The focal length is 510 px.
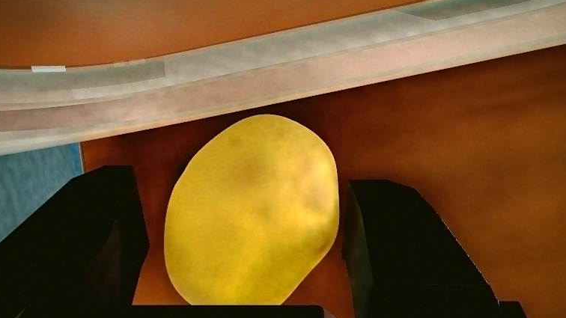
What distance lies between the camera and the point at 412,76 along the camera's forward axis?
0.13m

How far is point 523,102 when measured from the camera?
12.9 centimetres

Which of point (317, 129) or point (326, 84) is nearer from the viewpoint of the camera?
point (326, 84)

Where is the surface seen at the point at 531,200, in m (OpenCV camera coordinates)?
(0.064, 0.011, 0.130)

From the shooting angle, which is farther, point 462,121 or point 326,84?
point 462,121

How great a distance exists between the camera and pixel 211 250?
9.8 cm

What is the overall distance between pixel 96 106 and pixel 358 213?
0.06 m

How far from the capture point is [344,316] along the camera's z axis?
0.432ft

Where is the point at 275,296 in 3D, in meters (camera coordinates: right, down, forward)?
(-0.002, 0.028, 0.104)

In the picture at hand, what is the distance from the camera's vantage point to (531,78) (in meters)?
0.13

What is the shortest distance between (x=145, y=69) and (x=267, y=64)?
0.90 inches

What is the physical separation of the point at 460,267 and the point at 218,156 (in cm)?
5.1

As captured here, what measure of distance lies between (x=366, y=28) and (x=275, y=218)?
39 mm

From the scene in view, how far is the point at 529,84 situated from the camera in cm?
12.9

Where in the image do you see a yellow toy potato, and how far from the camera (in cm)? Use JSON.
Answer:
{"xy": [215, 245], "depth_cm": 9.8}

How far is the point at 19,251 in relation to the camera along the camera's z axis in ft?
0.28

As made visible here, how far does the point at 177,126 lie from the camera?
12.9 centimetres

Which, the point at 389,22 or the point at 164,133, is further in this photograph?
the point at 164,133
